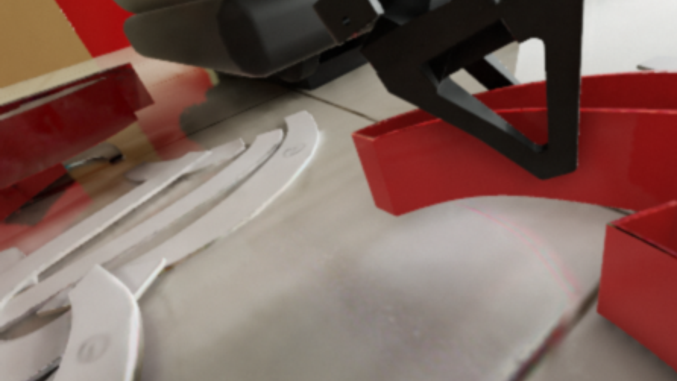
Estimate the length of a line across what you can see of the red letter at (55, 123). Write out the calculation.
Physical span ≈ 4.9 cm
Edge pixels: (43, 97), (71, 157)
Span in the image = √((71 − 43)² + (157 − 97)²) = 66 px
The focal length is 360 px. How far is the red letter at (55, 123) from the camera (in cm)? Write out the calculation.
Depth = focal length × physical span / span in the image = 360 × 4.9 / 66 = 26.7 cm
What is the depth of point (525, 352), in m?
0.122
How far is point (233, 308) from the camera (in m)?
0.169
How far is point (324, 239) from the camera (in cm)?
19.6
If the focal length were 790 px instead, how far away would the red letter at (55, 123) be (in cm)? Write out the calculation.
Depth = focal length × physical span / span in the image = 790 × 4.9 / 66 = 58.7 cm
